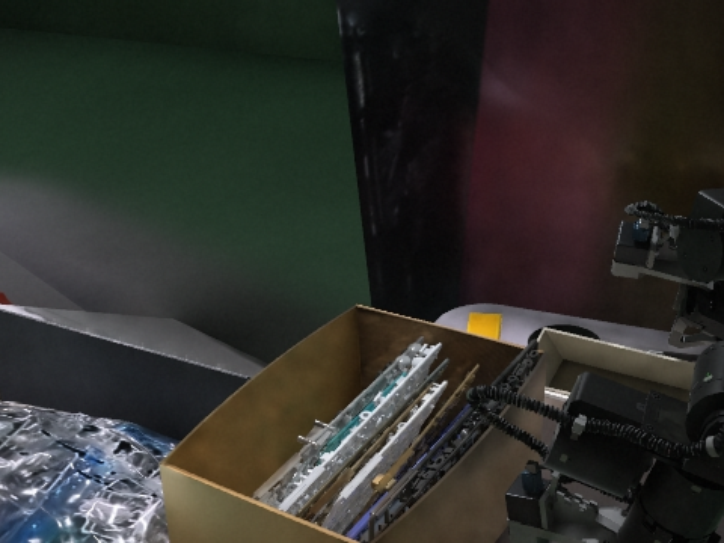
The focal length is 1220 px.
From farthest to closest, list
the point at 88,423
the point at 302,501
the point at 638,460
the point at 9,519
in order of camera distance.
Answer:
the point at 88,423, the point at 9,519, the point at 302,501, the point at 638,460

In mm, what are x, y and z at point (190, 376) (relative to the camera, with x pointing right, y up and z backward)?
(-200, -123, -1425)

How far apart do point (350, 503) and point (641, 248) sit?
339 mm

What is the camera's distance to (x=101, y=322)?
5.694 ft

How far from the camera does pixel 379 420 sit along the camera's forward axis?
1110 mm

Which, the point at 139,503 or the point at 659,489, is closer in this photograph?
the point at 659,489

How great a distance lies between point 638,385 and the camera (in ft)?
4.135

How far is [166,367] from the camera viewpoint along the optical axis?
1438 millimetres

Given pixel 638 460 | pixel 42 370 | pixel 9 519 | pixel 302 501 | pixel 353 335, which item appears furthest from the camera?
pixel 42 370

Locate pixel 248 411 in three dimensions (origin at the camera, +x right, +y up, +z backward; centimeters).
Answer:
(-10.1, -12.3, -107.6)

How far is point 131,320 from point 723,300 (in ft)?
3.306

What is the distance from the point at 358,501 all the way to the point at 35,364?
660 mm

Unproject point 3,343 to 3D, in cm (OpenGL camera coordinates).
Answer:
(-46.6, -9.3, -157.8)

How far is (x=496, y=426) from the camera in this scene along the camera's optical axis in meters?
0.909

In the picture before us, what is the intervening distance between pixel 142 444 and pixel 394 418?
1.583 feet

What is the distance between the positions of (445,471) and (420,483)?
0.046m

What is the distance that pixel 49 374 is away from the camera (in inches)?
61.84

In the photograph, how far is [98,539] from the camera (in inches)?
50.18

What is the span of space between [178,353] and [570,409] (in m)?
0.947

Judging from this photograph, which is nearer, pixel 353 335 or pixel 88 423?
pixel 353 335

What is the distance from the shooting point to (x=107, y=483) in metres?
1.341

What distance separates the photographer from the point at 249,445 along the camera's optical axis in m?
1.086

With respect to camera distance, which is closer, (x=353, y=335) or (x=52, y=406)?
(x=353, y=335)
